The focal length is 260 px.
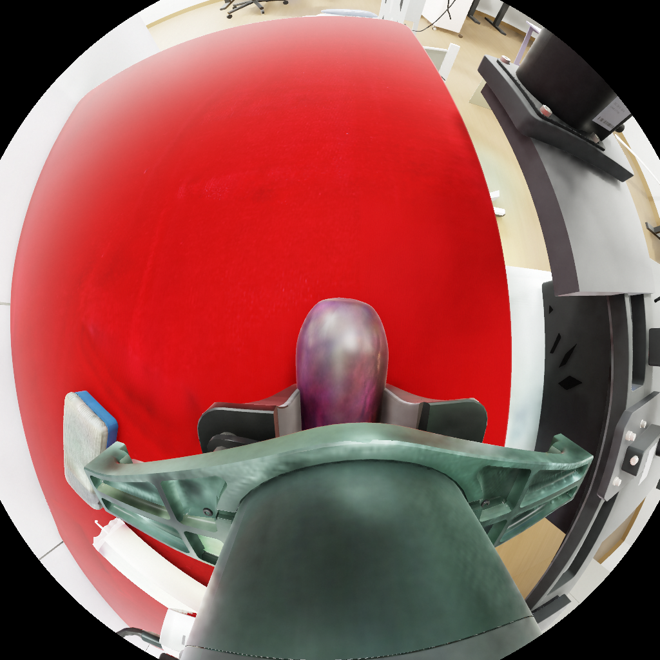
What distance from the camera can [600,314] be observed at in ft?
0.668

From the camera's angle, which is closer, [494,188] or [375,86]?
[375,86]

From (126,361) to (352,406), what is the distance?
0.175 m

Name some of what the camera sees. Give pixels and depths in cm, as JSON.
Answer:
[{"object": "white cylinder", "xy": [122, 529], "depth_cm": 13.1}, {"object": "purple eggplant", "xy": [350, 336], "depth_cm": 10.3}]

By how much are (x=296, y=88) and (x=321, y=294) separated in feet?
0.670

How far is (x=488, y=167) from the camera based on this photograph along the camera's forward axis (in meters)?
0.934

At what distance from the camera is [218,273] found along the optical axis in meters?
0.156

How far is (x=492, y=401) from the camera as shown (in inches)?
6.11

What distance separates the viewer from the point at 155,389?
15.3cm

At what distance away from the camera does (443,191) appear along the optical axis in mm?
159

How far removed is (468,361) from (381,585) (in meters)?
0.165

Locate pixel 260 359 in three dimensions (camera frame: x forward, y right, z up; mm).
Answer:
(155, -43, -19)

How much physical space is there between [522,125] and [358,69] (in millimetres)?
172

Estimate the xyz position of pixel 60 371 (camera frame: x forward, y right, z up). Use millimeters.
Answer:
(152, -271, -42)

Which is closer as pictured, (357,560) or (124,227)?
(357,560)

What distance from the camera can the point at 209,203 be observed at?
15.7cm

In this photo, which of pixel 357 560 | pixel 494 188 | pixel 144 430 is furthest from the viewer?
pixel 494 188

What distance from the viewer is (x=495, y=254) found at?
0.518 ft
